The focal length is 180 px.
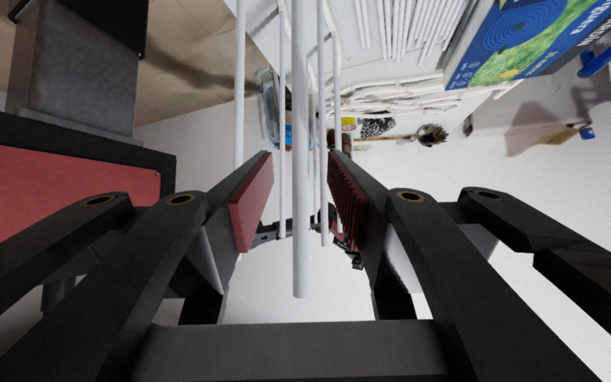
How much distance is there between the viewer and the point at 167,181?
0.471 meters

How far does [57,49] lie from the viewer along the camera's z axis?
320mm

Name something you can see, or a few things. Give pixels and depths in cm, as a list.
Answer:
- white rod [298, 12]: 13.4 cm

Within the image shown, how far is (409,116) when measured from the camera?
34.88 inches

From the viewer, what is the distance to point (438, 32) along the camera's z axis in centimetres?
44.4

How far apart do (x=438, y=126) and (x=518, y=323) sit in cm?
127.0

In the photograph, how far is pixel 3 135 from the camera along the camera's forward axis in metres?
0.264

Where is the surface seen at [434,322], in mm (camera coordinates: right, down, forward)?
(16, 16, 22)

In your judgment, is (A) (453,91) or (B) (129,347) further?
(A) (453,91)

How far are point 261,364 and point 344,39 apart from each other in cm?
62.2

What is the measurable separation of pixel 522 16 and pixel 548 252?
0.571 m

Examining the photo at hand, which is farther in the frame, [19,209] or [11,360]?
[19,209]

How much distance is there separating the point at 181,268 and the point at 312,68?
658 millimetres

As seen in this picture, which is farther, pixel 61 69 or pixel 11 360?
pixel 61 69

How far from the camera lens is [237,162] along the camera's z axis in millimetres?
208

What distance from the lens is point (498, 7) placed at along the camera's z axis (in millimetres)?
315

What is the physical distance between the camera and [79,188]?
327 millimetres

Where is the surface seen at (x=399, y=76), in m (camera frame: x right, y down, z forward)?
(0.317, -0.388, 0.606)
